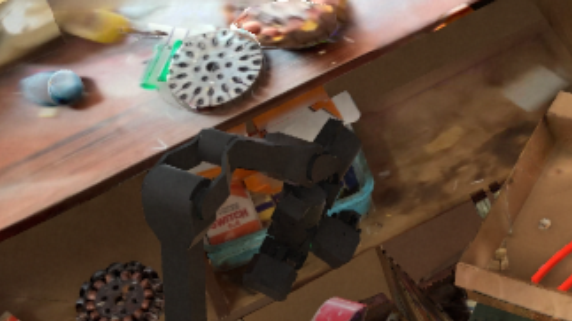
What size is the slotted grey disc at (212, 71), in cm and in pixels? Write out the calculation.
Actual span ≈ 12.1 cm
Opposite edges: (170, 86), (263, 55)
Apparent span = √((263 - 170)² + (86 - 55)²) = 98 px
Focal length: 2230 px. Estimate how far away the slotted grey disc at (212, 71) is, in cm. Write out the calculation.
Depth = focal length × actual span / apparent span = 2230 × 12.1 / 98 = 275.3 cm
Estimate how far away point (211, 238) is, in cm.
298.6
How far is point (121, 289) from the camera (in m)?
3.00
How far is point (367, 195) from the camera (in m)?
2.96
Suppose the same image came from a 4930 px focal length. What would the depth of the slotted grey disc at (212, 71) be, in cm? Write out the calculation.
Depth = focal length × actual span / apparent span = 4930 × 12.1 / 98 = 608.7 cm
